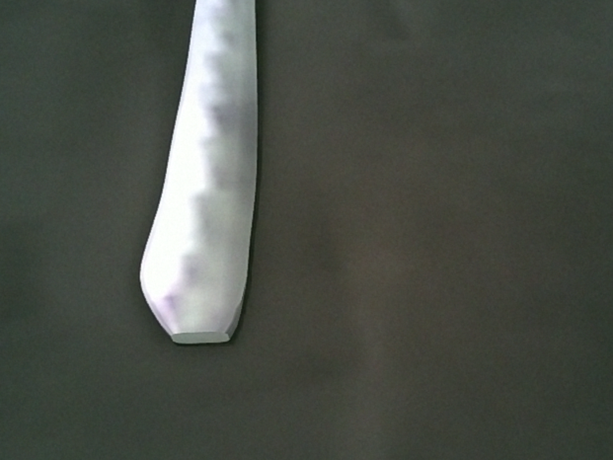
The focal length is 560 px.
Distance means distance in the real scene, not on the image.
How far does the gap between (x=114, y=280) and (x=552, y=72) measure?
10.5cm

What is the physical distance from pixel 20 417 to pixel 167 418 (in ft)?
0.059

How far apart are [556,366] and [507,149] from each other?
0.152ft

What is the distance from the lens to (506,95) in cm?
12.2

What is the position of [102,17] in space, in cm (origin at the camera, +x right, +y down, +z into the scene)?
(-3.9, -4.1, 11.7)

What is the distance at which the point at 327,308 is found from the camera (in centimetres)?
9.0

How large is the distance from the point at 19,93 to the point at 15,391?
0.052 metres

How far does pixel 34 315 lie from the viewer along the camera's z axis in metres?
0.085

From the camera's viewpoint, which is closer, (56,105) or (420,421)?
(420,421)

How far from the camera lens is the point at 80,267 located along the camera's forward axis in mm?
89

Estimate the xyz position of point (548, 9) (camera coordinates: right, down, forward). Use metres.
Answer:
(0.062, -0.056, 0.140)

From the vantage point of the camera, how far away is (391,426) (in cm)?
8.2

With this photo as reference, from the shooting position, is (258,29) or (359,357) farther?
(258,29)

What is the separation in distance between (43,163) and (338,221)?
0.049m

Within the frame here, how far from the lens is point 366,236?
98 mm

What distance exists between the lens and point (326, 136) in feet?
0.357

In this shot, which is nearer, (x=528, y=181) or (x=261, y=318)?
(x=261, y=318)

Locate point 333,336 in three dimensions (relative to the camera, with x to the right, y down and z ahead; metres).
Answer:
(0.004, 0.017, 0.088)

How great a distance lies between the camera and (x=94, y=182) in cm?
9.7

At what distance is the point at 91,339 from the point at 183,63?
0.184 feet

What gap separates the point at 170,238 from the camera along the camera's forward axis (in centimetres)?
9.0
